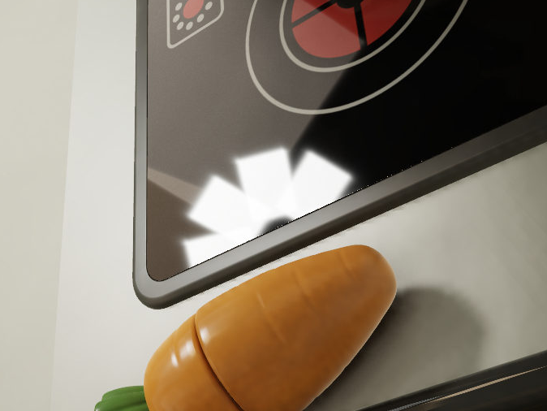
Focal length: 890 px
1. From where the camera stands, is the spot at [496, 317] or the spot at [162, 317] closer?
A) the spot at [162, 317]
B) the spot at [496, 317]
B
2. Between the spot at [340, 80] and the orange carrot seen at [273, 316], what's the distance?
A) 9.1cm
B) 15.2cm
C) 25.3cm
A
3. Compute the norm of the vector from the spot at [387, 383] to the spot at [162, 317].
A) 15.0cm
B) 9.0cm
B
4. Which is further off, the orange carrot seen at [273, 316] or the spot at [121, 59]?
A) the spot at [121, 59]
B) the orange carrot seen at [273, 316]
A
5. Depth estimate for the spot at [171, 365], please.
A) 10.3cm
B) 22.5cm
B
6. Is the spot at [236, 297] set back farther from the camera than the spot at [340, 80]?
A) Yes
B) No
B
